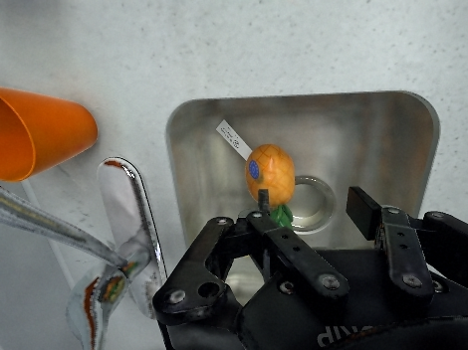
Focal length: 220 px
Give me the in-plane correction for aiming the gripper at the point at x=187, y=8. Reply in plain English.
99 mm left and 142 mm up should do it.

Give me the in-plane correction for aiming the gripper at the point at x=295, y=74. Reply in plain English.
4 mm left and 90 mm up should do it.

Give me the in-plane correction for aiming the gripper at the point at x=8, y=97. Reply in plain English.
225 mm left and 70 mm up should do it.

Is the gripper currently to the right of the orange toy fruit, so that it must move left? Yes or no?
Yes.

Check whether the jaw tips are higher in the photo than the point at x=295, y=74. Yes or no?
No.

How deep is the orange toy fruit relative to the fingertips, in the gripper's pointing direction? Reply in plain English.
That'd be 148 mm.

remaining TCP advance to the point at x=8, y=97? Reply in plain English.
The point at x=8, y=97 is 23 mm ahead.

